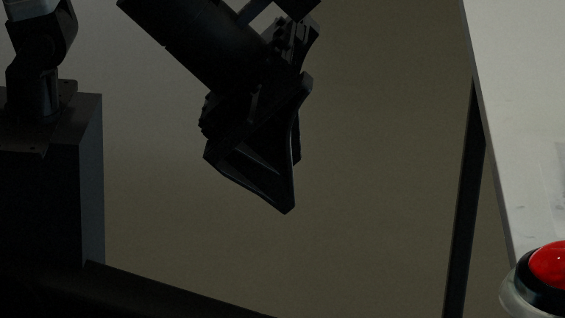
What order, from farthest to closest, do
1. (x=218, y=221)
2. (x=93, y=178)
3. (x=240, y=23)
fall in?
(x=218, y=221)
(x=93, y=178)
(x=240, y=23)

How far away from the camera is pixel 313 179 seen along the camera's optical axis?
303.4cm

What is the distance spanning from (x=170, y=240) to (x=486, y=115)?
1225 millimetres

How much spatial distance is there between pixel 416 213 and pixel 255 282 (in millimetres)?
451

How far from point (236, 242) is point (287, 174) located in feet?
5.804

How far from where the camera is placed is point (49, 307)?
1616 millimetres

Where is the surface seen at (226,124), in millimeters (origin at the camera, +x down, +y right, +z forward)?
(-27, -42, 1021)

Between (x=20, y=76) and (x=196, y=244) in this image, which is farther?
(x=196, y=244)

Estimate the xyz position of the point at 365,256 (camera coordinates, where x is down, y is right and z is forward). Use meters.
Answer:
(0.201, 0.170, 2.758)

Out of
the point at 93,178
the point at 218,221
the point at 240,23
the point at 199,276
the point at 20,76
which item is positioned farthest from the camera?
the point at 218,221

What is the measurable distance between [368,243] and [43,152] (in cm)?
135.3

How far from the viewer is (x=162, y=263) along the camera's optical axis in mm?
2702

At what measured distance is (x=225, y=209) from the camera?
2899 mm

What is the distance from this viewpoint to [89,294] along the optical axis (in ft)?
5.259

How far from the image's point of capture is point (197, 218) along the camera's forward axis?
285.9 centimetres

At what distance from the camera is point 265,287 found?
2.642m

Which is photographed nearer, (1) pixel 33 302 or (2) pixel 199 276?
(1) pixel 33 302

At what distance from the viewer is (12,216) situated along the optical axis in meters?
1.617

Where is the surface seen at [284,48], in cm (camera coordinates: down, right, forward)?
(-8.2, 0.1, 99.5)

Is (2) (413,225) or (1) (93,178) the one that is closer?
(1) (93,178)

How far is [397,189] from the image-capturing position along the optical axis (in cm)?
301.0

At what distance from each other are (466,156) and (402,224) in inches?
35.80

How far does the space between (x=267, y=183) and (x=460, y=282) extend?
111.2 centimetres
